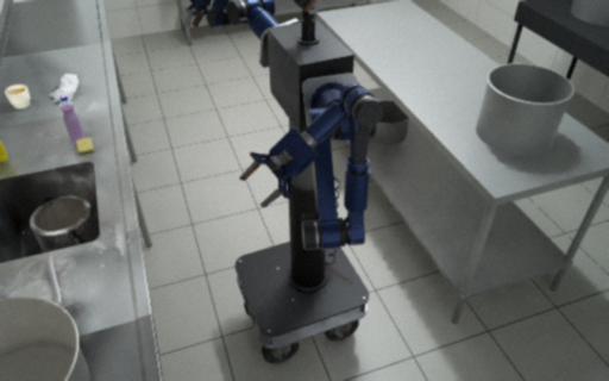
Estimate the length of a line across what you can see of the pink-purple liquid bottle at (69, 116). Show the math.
Physical size ≈ 18.1 cm
Edges: (64, 101), (78, 139)
Apparent size = √((78 - 64)² + (139 - 101)²) = 40 px
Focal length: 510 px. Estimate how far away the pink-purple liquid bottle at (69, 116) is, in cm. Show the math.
Depth = focal length × physical size / apparent size = 510 × 18.1 / 40 = 230.8 cm
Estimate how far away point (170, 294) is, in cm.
276.1
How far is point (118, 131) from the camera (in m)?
2.34
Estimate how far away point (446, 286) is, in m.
2.80
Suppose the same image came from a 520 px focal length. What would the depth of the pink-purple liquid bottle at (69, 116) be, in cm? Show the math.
Depth = focal length × physical size / apparent size = 520 × 18.1 / 40 = 235.3 cm
